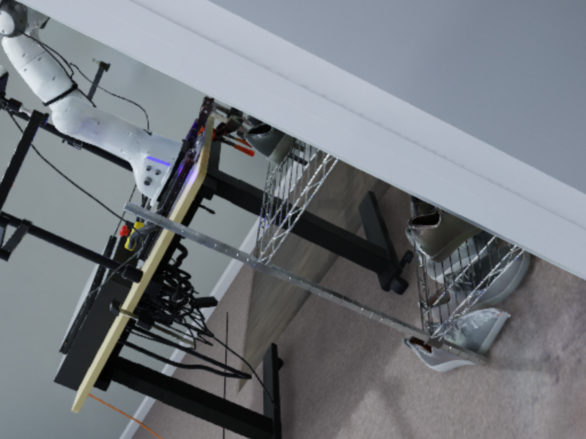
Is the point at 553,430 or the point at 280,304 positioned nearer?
the point at 553,430

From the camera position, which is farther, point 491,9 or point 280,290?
point 280,290

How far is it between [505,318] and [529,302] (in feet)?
0.23

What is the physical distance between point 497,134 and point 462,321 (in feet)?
2.53

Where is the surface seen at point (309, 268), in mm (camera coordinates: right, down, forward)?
(70, 209, 3387)

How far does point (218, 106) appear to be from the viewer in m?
2.47

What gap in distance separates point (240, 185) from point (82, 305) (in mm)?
618

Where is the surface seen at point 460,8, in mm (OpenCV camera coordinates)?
(222, -280, 1059)

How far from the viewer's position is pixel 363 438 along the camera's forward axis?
7.247 feet

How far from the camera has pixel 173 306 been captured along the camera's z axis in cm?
240.9

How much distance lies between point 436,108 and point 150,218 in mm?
704

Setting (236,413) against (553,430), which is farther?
(236,413)

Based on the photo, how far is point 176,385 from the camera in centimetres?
261.5

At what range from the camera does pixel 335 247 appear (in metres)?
2.38

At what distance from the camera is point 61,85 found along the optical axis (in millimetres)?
2319

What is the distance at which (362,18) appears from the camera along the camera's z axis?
1.07 metres

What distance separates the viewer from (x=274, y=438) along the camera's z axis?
264.3 centimetres
